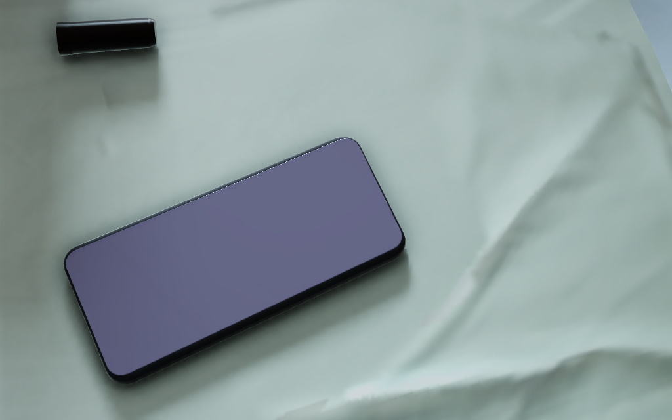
Prompt: Quick one: depth of the spot at column 117, row 264? Answer in inches.
Response: About 27.7 in

Prompt: Quick one: depth of the black marker cap near column 99, row 40? Answer in inches.
Response: About 29.5 in

Prompt: Quick one: depth of the spot at column 597, row 207? Answer in inches.
Response: About 28.4 in

